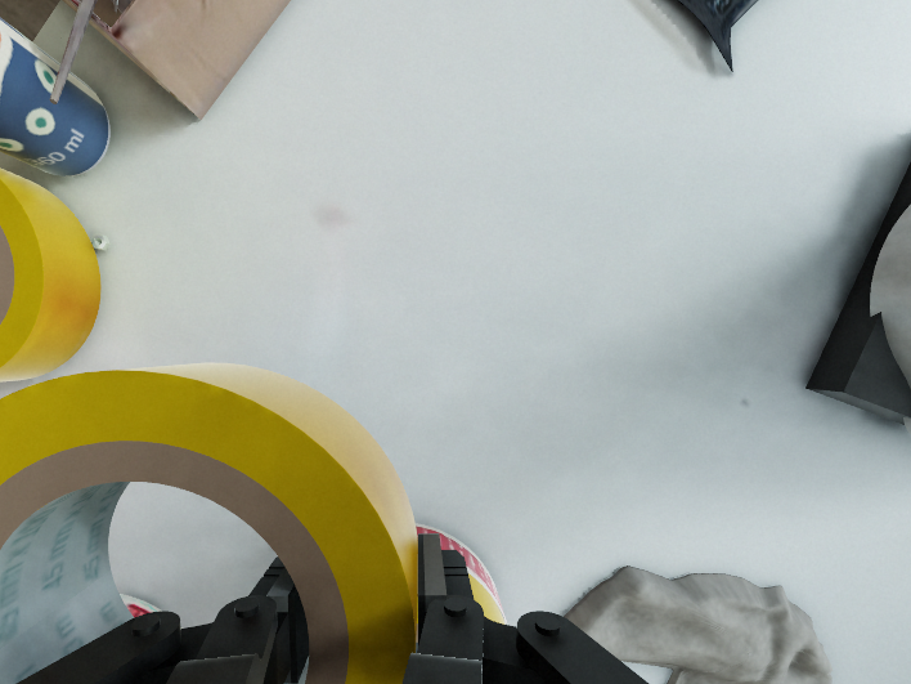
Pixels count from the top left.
Which side would I find the grey cleaning cloth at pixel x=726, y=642 on relative to my fingers, left or right? Answer: right
The grey cleaning cloth is how far from the camera (cm)? Answer: 28.0
